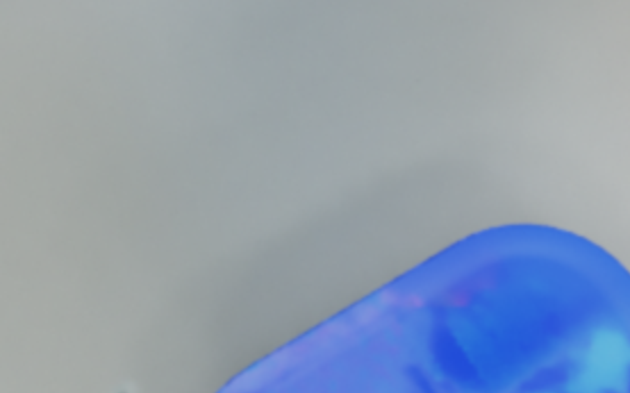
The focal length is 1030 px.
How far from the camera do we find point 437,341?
0.271m

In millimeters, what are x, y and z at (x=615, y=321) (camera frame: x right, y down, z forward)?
(80, 34, 269)

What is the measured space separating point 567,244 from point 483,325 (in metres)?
0.034

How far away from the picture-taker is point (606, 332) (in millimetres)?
268

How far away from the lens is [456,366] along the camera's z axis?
0.268 meters

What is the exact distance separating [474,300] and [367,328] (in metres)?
0.030

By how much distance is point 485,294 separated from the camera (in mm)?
276

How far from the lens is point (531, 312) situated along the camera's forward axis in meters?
0.273

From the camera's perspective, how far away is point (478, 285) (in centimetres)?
27.8

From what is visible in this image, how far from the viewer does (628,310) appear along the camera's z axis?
270mm

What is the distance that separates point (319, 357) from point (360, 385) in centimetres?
1.3

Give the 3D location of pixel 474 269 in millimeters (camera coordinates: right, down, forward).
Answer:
(44, 20, 280)

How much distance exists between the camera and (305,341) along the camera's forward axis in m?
0.273

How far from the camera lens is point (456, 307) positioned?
275 mm

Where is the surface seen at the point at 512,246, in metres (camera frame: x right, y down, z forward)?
(0.055, 0.014, 0.281)
